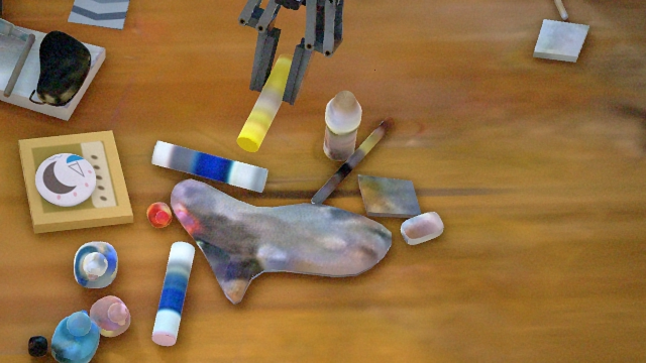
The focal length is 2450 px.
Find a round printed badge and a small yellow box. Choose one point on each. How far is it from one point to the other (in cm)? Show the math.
Round printed badge: pixel (62, 182), depth: about 231.6 cm
Small yellow box: pixel (101, 155), depth: about 234.4 cm
Offset in the image plane: about 4.3 cm
Depth offset = 234.4 - 231.6 = 2.8 cm
Straight-line distance = sqrt(offset in the image plane^2 + depth offset^2) = sqrt(4.3^2 + 2.8^2) = 5.1 cm
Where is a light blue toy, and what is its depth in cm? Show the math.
Pixel: (69, 334)
Edges: (52, 336), (99, 336)
Size in pixels = 99 - 52 = 47 px
Actual size: about 4.3 cm
Distance = focal length * actual size / size in pixels = 2450 * 4.3 / 47 = 224.1 cm
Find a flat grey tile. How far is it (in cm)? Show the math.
Pixel: (386, 194)
Edges: (361, 195), (416, 197)
Size in pixels = sqrt((416 - 361)^2 + (197 - 195)^2) = 55 px
Actual size: about 5.3 cm
Distance = focal length * actual size / size in pixels = 2450 * 5.3 / 55 = 236.1 cm
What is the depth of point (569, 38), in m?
2.460
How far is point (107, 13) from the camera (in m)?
2.450
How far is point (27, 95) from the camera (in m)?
2.370
